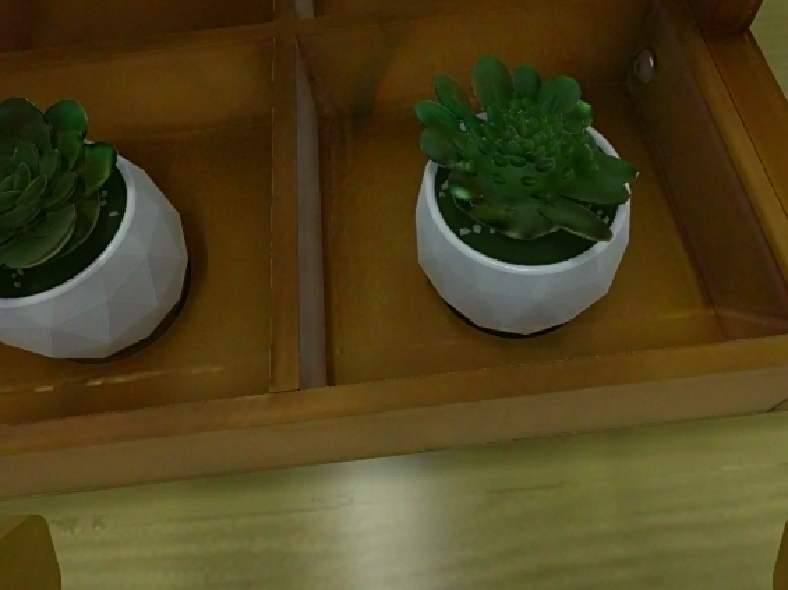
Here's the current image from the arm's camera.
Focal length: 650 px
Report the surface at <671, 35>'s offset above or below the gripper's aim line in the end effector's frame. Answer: 4.7 centimeters up.
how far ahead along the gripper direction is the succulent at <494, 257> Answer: 8.7 centimeters.
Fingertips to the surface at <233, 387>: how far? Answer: 12.6 centimeters.
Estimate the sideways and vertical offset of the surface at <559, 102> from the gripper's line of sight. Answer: 3.8 centimeters to the right, 3.4 centimeters up.
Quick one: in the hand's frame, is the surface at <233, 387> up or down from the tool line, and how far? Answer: 5.0 centimeters down.
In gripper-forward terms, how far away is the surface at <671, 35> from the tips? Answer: 15.2 centimeters.
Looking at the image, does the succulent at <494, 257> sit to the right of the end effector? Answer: Yes.
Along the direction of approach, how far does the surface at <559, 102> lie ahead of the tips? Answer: 10.8 centimeters.
